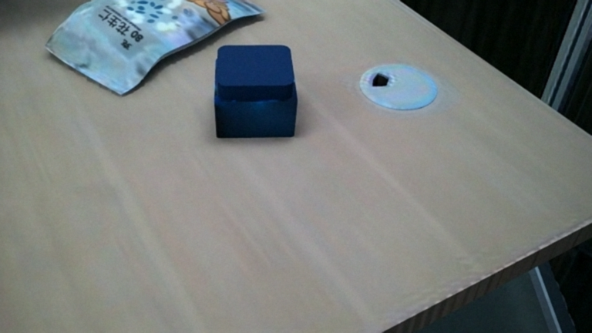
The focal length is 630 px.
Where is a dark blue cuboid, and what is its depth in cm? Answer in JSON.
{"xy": [247, 104], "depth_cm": 49.0}
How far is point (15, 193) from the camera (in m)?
0.456
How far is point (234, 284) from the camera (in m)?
0.405
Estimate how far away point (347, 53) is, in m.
0.612
